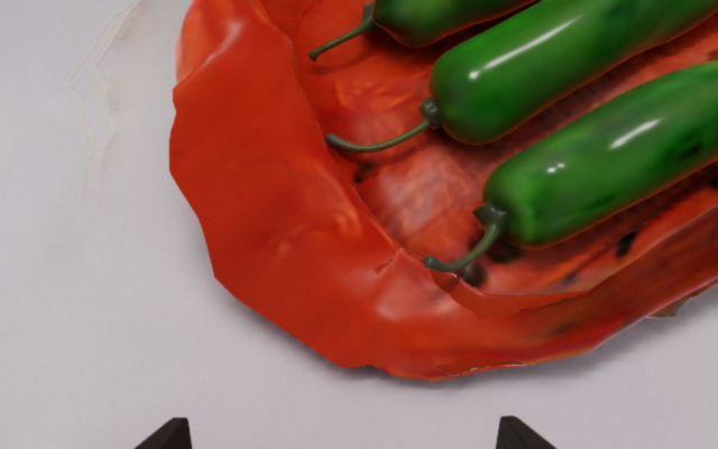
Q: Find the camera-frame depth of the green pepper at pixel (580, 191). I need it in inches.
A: 6.4 inches.
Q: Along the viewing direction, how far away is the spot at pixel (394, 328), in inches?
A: 6.8 inches.
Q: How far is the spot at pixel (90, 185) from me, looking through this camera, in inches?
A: 9.2 inches.
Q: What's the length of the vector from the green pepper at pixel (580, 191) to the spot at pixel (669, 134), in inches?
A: 1.3 inches.
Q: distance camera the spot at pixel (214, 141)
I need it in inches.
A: 6.9 inches.
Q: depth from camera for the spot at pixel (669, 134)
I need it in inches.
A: 6.4 inches.
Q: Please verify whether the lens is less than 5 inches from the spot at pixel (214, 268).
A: No.
